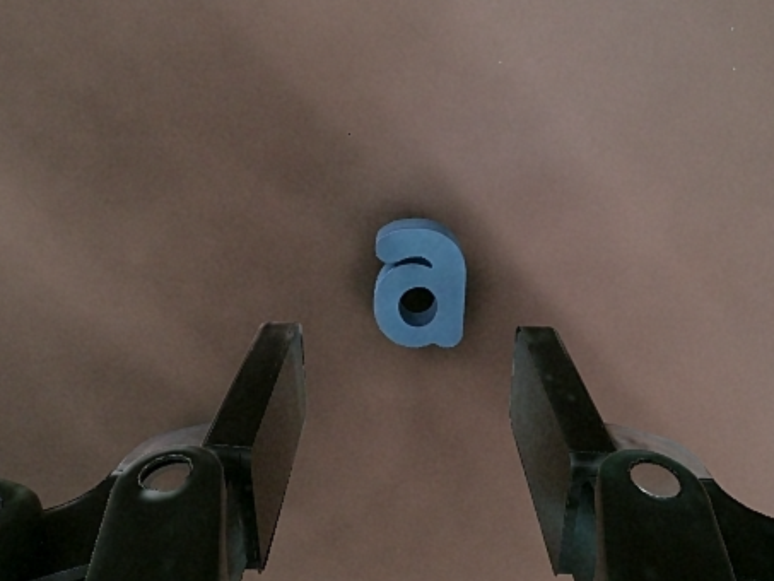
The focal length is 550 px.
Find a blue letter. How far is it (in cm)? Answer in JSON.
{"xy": [417, 240], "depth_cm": 13.4}
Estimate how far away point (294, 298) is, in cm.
15.0
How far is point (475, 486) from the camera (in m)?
0.18
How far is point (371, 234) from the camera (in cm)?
14.2
